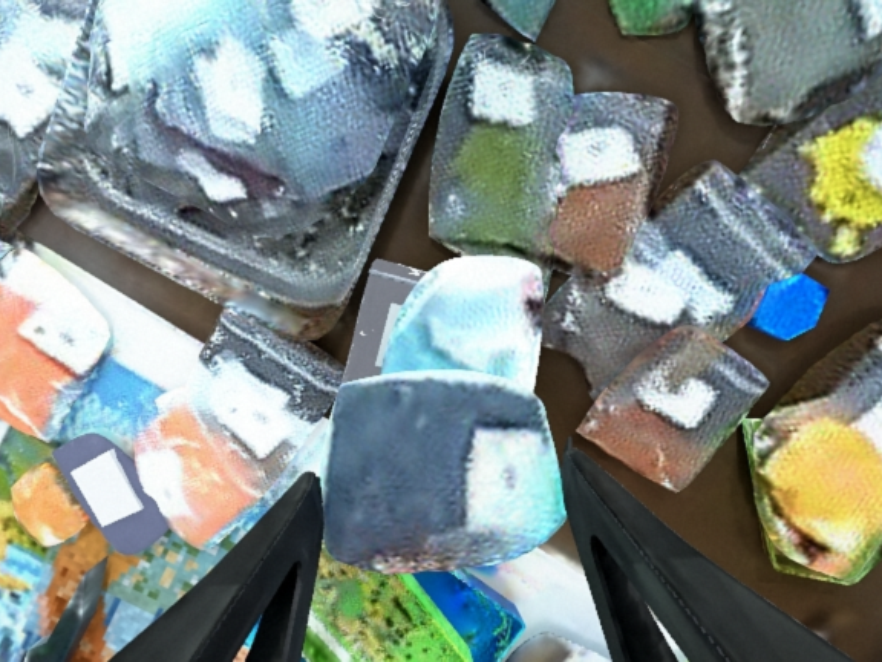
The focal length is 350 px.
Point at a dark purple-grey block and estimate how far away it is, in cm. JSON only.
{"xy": [135, 512], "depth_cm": 14.9}
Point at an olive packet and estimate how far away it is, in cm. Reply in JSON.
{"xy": [515, 132], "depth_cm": 13.6}
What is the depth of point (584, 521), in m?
0.08
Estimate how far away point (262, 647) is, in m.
0.07
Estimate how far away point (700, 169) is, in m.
0.14
